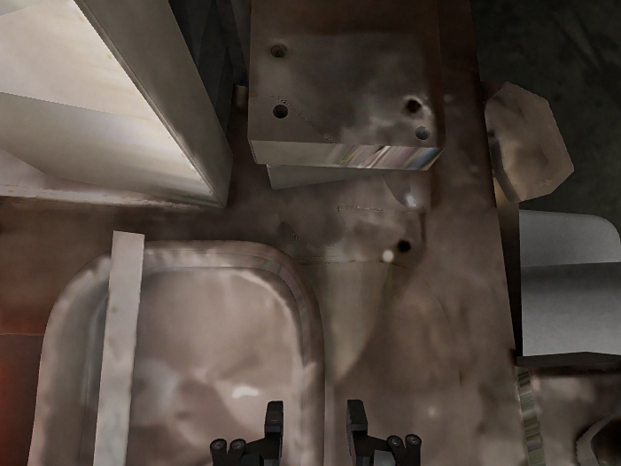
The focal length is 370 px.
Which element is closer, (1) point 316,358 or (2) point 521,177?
(1) point 316,358

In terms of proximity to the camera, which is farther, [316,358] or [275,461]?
[316,358]

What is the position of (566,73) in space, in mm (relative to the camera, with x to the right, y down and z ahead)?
(868, -539, 1228)

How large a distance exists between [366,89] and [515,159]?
0.169 metres

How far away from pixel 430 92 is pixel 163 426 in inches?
9.80

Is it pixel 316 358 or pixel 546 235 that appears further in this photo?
pixel 546 235

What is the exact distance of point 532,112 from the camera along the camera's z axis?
1.038ft

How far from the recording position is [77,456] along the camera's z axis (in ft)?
0.681

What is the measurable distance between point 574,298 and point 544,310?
4.6 centimetres

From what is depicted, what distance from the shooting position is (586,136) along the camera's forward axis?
117.4 centimetres

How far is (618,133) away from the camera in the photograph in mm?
1179

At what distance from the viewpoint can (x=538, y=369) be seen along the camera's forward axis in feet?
0.763

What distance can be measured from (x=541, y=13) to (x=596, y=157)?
0.553 meters

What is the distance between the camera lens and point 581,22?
4.195 feet

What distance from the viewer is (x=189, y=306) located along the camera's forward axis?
0.755 feet

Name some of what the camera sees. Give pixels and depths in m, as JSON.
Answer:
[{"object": "flat grey strip", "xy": [120, 287], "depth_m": 0.204}]

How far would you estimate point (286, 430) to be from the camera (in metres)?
0.214

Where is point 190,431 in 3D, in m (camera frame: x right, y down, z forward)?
(-0.070, 0.115, 0.213)
